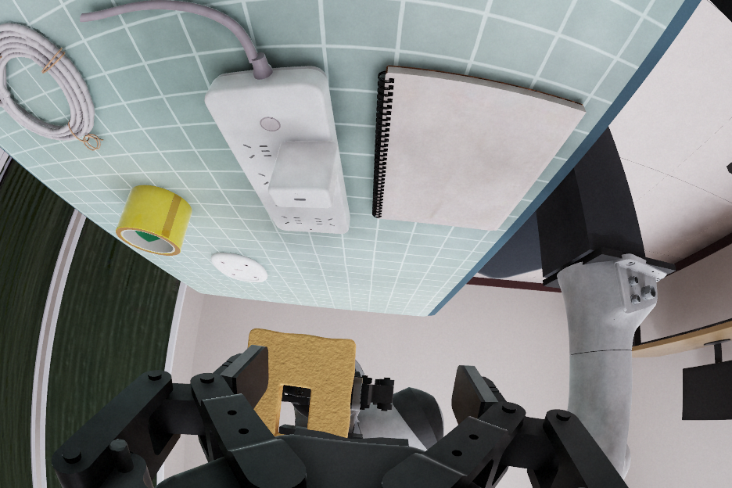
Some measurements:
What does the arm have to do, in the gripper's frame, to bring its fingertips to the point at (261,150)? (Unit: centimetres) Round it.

You'd move 9 cm to the left, 13 cm up and 12 cm forward.

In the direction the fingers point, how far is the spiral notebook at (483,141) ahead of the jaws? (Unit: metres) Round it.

Estimated 0.11 m.

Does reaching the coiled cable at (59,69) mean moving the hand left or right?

Left, judging by the image.

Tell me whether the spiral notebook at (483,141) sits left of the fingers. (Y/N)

N

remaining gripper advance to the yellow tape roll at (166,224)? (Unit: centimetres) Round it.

That'd be 22 cm.

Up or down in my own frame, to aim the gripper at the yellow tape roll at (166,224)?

It's up in the gripper's frame.

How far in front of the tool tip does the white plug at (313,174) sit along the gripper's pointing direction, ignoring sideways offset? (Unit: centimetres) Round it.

About 9 cm.

